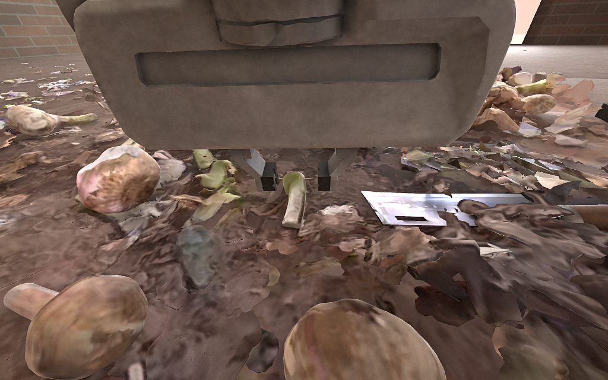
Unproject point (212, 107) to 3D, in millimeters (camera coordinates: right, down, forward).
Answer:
(-49, -44, 120)

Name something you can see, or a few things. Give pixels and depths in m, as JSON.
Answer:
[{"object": "cleaver", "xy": [387, 217], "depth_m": 0.155}, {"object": "cut garlic stalk", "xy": [295, 180], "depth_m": 0.193}, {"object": "brownish garlic bulb", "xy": [103, 325], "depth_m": 0.094}]

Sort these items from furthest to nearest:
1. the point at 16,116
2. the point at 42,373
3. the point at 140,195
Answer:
the point at 16,116 > the point at 140,195 > the point at 42,373

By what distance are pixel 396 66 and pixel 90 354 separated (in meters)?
0.179

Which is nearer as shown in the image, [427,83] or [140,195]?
[427,83]

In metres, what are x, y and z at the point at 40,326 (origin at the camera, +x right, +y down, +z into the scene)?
(-0.101, 0.052, 0.087)

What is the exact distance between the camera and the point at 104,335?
3.72 inches

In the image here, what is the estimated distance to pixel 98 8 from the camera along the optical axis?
9.3cm

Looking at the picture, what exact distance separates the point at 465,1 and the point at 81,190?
0.251m

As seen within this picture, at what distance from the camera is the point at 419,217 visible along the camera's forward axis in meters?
0.157

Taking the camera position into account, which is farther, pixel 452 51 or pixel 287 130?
pixel 287 130

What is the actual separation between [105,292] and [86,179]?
11.4 centimetres

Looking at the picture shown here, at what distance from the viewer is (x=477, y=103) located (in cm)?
11.1

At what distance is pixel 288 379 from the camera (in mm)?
76

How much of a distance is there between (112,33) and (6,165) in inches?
11.47

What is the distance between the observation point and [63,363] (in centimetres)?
8.6

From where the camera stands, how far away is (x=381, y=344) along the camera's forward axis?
0.072 meters

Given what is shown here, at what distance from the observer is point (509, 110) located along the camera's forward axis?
35.2 cm
